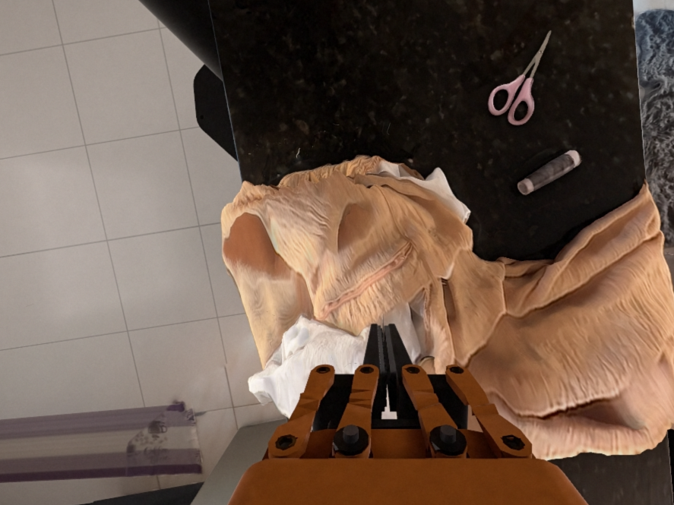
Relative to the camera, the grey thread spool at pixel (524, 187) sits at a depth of 24.5 centimeters.
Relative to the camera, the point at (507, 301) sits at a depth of 23.2 centimeters.
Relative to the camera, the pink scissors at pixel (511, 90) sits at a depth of 24.6 centimeters.
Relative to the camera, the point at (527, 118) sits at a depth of 24.6 centimeters.
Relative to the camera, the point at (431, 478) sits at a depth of 6.6 centimeters.
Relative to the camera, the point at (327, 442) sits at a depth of 9.2 centimeters.
